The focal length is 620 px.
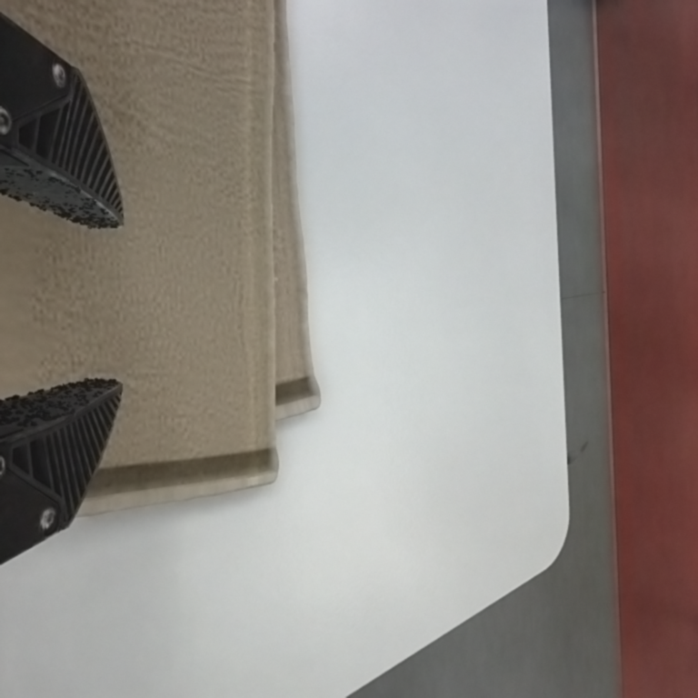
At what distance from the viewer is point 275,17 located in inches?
12.32

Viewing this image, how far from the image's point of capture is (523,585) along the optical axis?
1843mm

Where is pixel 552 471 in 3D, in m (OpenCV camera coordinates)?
(0.162, 0.097, 0.497)

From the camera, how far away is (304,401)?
33.2 centimetres

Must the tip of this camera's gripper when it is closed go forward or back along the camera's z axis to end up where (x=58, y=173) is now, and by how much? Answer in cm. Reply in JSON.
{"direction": "back", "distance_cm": 5.8}

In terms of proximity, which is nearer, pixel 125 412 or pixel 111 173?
pixel 111 173

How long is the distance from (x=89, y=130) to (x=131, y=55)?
0.438ft

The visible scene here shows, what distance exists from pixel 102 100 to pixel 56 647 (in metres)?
0.233

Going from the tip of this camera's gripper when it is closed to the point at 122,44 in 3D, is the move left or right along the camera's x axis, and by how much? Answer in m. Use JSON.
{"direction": "left", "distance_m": 0.021}

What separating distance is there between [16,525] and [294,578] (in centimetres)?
23.5

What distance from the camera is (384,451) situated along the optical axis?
38.2 cm

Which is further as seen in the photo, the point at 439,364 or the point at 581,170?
the point at 581,170

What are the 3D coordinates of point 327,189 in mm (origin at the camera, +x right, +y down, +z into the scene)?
(-12, -88, 345)

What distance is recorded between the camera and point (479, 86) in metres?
0.419

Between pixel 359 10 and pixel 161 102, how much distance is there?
0.471 ft

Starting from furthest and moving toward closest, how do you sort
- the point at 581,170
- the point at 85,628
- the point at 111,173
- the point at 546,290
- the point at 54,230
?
the point at 581,170, the point at 546,290, the point at 85,628, the point at 54,230, the point at 111,173

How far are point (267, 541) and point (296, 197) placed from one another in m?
0.183

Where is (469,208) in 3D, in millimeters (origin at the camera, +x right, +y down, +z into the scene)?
(81, -94, 419)

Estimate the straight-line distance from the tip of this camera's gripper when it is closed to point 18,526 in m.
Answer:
0.084

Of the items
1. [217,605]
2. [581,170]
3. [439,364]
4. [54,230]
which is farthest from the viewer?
[581,170]

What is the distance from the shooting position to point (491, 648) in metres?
1.758

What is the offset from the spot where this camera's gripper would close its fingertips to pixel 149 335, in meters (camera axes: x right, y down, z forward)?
(-0.013, 0.008, 0.078)

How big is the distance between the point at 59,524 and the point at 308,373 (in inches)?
7.69

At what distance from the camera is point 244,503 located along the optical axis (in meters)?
0.322

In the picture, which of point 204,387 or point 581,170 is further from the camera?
point 581,170

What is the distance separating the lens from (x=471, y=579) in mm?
441

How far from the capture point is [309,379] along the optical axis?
1.101ft
